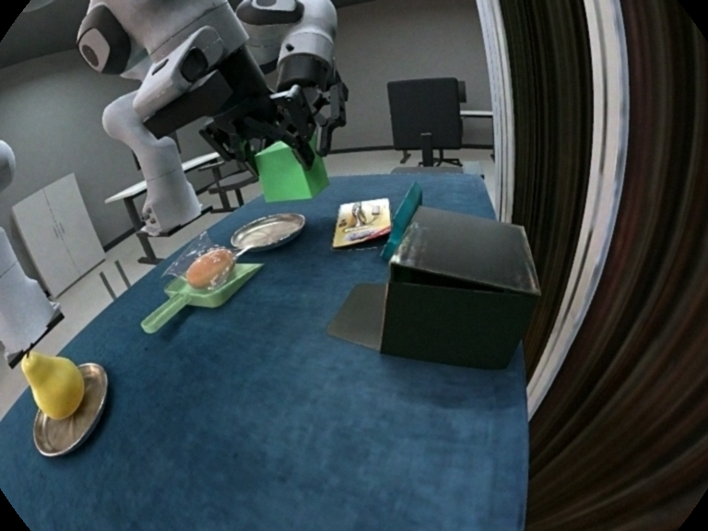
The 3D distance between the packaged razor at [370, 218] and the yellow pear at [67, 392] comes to 489 mm.
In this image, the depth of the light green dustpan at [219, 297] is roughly 327 mm.
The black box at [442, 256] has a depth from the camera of 192 mm.
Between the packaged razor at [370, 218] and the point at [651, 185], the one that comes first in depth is the point at [651, 185].
